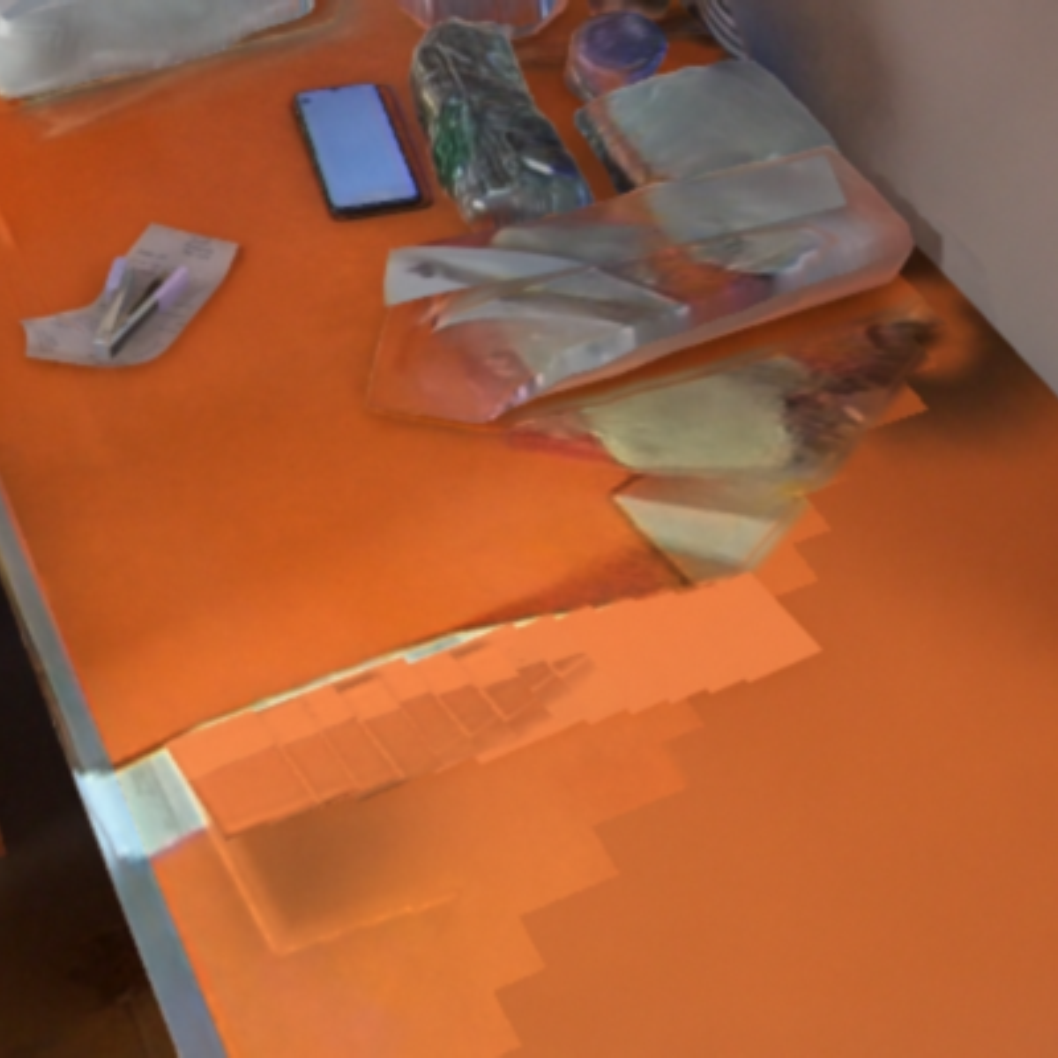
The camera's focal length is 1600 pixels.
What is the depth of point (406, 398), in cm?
118.3
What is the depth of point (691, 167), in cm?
131.7
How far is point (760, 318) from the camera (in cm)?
125.5
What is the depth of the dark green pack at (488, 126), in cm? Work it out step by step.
True size ≈ 10.0 cm
Edge pixels: (428, 160), (533, 102)
Apparent size = √((533 - 428)² + (160 - 102)²) = 120 px
Distance from the camera = focal length × true size / apparent size = 1600 × 10.0 / 120 = 133.3 cm
